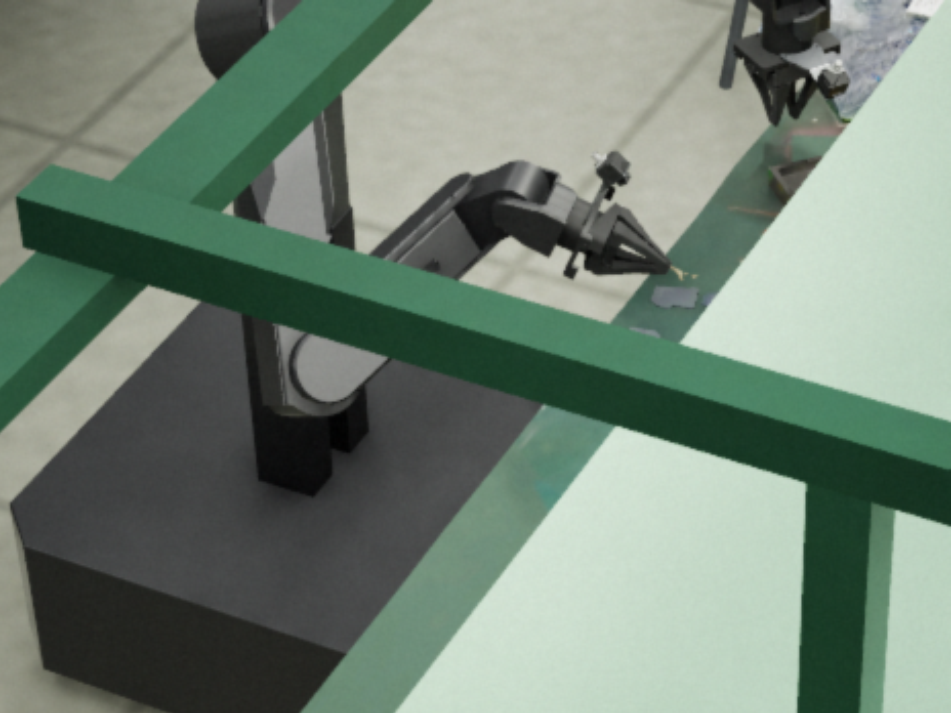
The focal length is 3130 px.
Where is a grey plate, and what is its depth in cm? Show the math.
Position in the image: (683, 300)
Edge pixels: (651, 298), (696, 298)
Size in the image = 696 - 651 = 45 px
True size ≈ 4.8 cm
Distance = focal length × true size / size in the image = 3130 × 4.8 / 45 = 333.9 cm
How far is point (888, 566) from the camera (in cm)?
183.5
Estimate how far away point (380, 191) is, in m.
4.859
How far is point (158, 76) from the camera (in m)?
5.148
